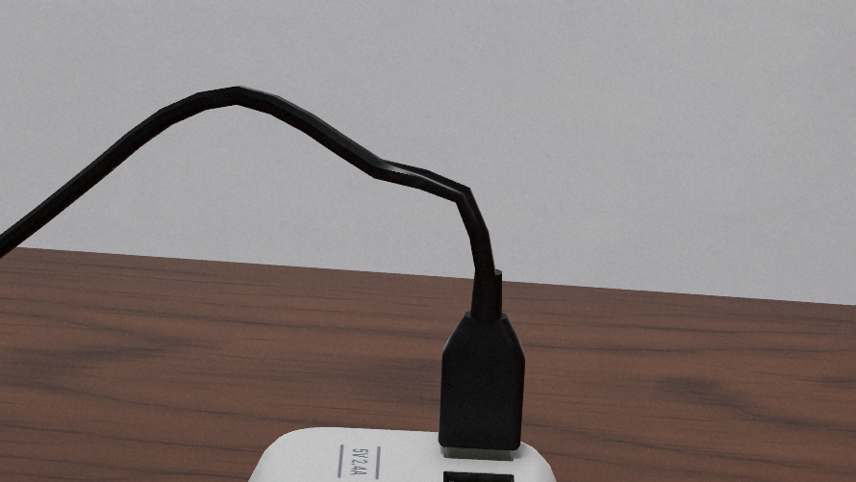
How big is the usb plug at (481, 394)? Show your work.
Physical span ≈ 3.5 cm
Endpoints: (478, 459), (487, 284)
Span in pixels = √((487 − 478)² + (459 − 284)²) = 175 px
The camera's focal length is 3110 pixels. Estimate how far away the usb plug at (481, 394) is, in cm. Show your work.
Distance from the camera = focal length × physical span / span in pixels = 3110 × 3.5 / 175 = 62.2 cm
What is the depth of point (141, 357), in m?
0.81
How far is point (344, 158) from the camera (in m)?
0.58
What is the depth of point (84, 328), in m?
0.83
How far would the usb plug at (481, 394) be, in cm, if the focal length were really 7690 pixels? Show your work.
Distance from the camera = focal length × physical span / span in pixels = 7690 × 3.5 / 175 = 153.8 cm
